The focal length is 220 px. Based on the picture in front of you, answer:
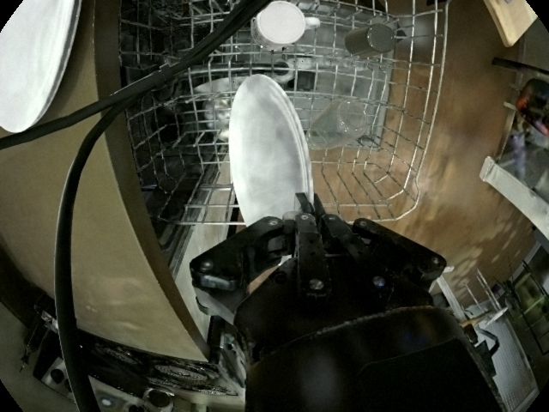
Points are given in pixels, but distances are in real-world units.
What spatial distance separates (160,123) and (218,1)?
452 millimetres

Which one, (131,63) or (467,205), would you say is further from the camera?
(467,205)

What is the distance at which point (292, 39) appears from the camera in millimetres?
293

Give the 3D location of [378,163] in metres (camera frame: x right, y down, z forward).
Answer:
(0.591, -0.241, 1.159)

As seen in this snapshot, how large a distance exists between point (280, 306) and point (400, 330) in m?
0.045

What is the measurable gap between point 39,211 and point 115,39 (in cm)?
26.3

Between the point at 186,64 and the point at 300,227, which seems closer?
the point at 186,64

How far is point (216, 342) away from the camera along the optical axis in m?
0.537

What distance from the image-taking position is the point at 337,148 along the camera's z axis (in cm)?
111.2

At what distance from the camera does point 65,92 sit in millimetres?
123

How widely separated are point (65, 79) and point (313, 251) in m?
0.248

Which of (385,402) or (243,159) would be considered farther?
(243,159)

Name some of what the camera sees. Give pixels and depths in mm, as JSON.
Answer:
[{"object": "white plate", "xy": [271, 115], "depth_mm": 198}, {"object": "clear glass container", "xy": [342, 126], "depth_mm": 315}, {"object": "white mug", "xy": [292, 21], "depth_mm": 274}, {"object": "dishwasher rack", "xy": [280, 71], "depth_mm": 397}]

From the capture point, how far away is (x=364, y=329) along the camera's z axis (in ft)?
0.130

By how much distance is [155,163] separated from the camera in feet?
2.169

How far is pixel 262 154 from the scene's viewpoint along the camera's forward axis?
23.8 cm

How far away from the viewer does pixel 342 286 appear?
0.083 m

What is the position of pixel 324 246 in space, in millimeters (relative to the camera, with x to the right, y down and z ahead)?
(29, 24, 126)
